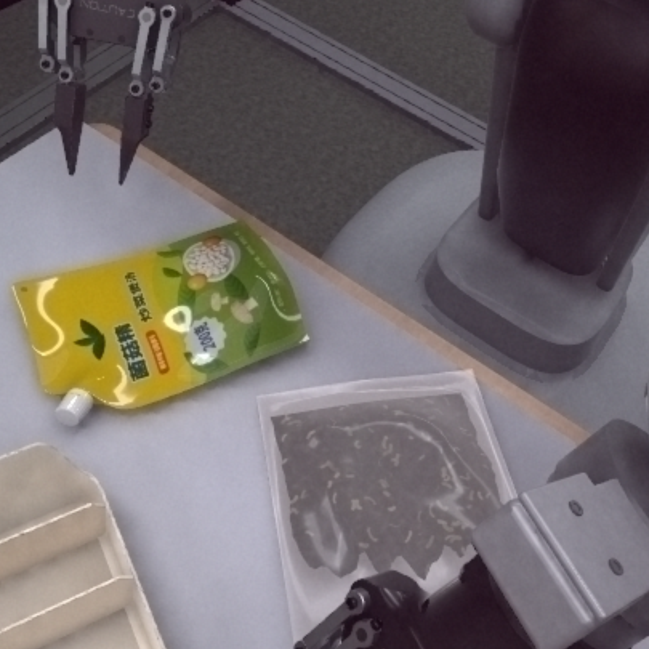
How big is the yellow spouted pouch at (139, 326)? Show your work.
Physical span ≈ 20.5 cm
Opposite edges: (35, 355), (291, 285)
Span in pixels = √((291 − 35)² + (355 − 285)²) = 265 px
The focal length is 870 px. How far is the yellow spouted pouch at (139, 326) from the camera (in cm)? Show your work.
Distance = focal length × physical span ÷ span in pixels = 870 × 20.5 ÷ 265 = 67.3 cm
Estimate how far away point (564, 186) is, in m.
0.89
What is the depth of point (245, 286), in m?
0.70
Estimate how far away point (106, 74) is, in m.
1.75
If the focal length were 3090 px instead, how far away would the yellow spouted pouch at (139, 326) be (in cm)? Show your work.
Distance = focal length × physical span ÷ span in pixels = 3090 × 20.5 ÷ 265 = 239.0 cm
